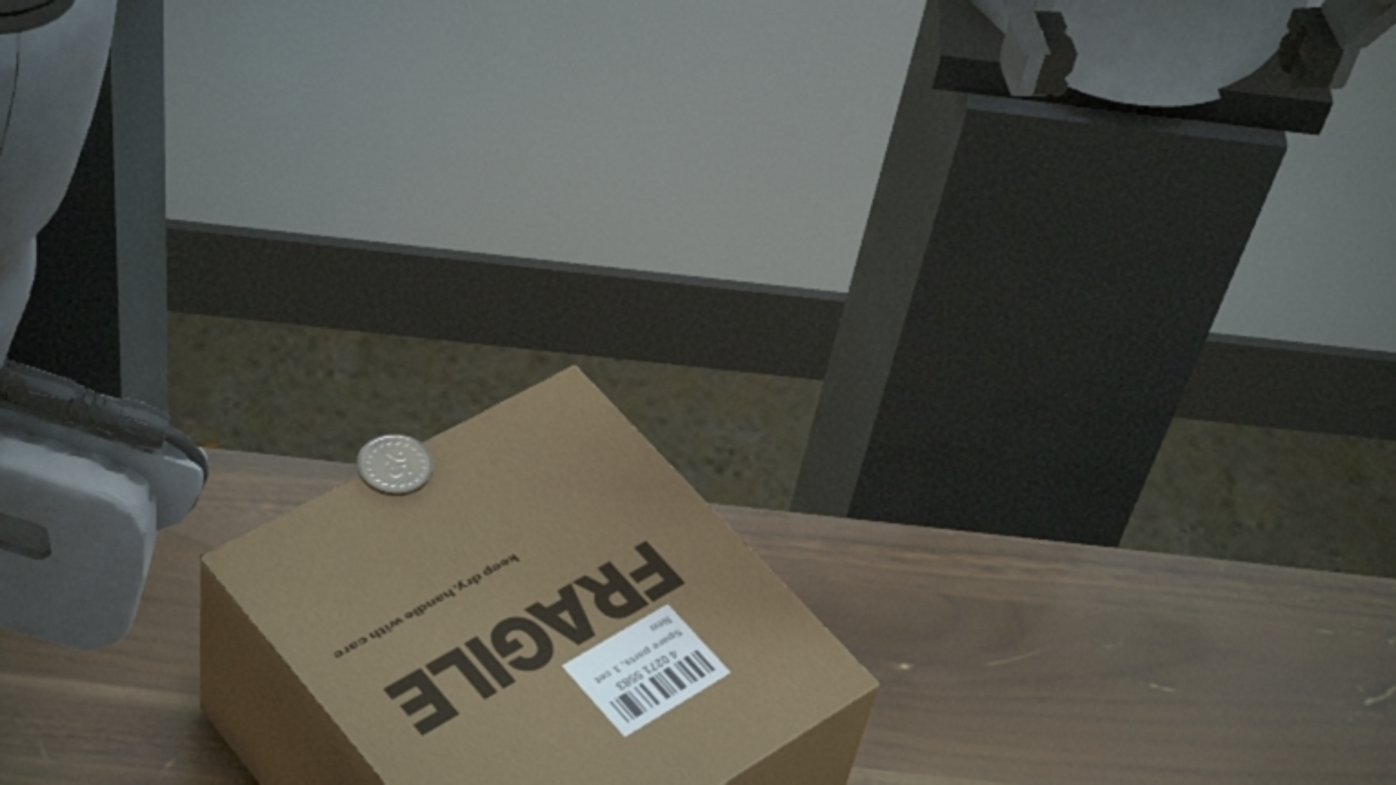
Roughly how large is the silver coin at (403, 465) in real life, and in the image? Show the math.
Actual size ≈ 2.4 cm
Endpoints: (356, 465), (432, 465)
Apparent size = 432 − 356 = 76 px
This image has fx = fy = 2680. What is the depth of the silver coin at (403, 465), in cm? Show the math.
Depth = focal length × actual size / apparent size = 2680 × 2.4 / 76 = 84.6 cm
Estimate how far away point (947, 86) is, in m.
1.137
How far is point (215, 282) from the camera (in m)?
2.112
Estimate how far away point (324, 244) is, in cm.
207.8
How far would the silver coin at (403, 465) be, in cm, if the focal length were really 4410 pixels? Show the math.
Depth = focal length × actual size / apparent size = 4410 × 2.4 / 76 = 139.3 cm
